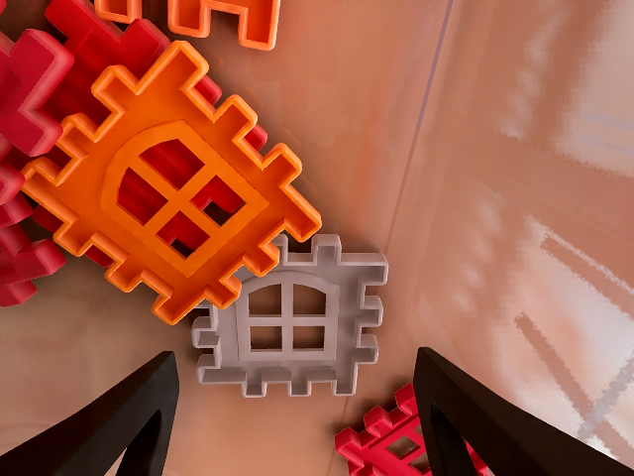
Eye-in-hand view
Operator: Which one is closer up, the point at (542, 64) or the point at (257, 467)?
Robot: the point at (542, 64)
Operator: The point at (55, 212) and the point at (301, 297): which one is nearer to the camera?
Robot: the point at (55, 212)
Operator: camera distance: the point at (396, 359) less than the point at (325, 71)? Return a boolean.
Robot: false
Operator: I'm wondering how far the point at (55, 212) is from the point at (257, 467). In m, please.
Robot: about 0.114 m
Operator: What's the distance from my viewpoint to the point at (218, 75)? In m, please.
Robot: about 0.092 m
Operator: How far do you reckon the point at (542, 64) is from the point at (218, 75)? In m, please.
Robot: about 0.075 m
